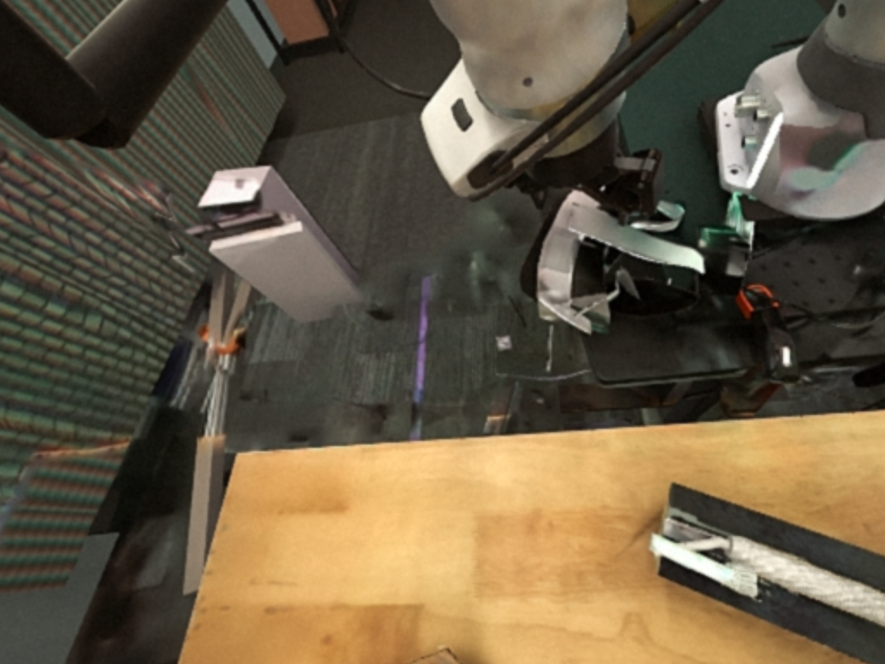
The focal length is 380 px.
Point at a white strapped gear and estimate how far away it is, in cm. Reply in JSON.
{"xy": [588, 249], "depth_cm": 38.7}
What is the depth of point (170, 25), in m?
0.17
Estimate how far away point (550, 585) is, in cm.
33.5
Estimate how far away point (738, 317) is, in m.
0.39
